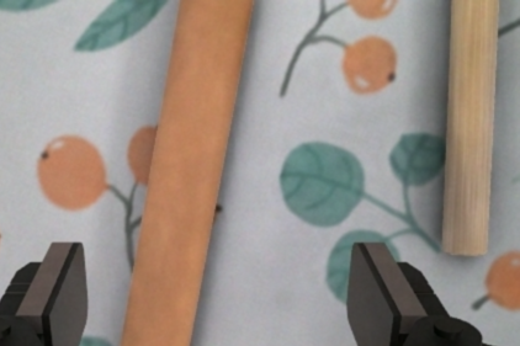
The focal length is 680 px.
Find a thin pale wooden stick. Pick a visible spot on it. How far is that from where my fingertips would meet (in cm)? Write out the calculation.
Where the fingertips would meet: pixel (217, 277), depth ≈ 16.9 cm
Thin pale wooden stick: pixel (482, 21), depth ≈ 25.3 cm
Ahead = object depth - fingertip depth = 25.3 - 16.9 = 8.4 cm
Right of the fingertips ≈ 10.0 cm
Down from the fingertips ≈ -9.0 cm
Distance = √(ahead² + right² + down²) = √(8.4² + 10.0² + (-9.0)²) = 15.9 cm
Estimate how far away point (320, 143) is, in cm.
27.6
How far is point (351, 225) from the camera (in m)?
0.281
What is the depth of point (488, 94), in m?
0.257
